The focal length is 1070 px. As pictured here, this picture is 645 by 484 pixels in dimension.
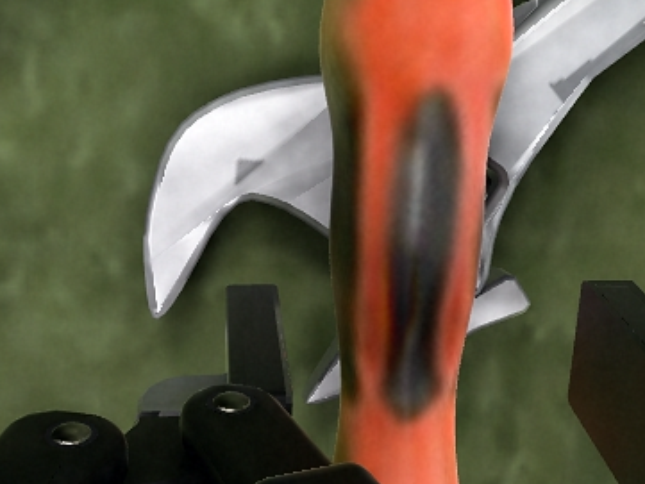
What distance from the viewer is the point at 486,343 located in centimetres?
22.5

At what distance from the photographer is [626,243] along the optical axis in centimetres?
22.5

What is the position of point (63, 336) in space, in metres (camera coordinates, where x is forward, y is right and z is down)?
(0.215, -0.054, 0.020)

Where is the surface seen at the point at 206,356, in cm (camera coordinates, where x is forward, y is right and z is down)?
(21.9, -2.4, 2.4)

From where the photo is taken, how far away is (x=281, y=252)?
21.8cm

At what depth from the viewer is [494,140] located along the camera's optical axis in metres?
0.206

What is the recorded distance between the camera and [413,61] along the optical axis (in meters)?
0.169

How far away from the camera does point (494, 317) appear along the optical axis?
8.26 inches

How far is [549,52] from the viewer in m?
0.205

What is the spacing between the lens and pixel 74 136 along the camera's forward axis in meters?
0.210

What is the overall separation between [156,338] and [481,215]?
0.074 meters
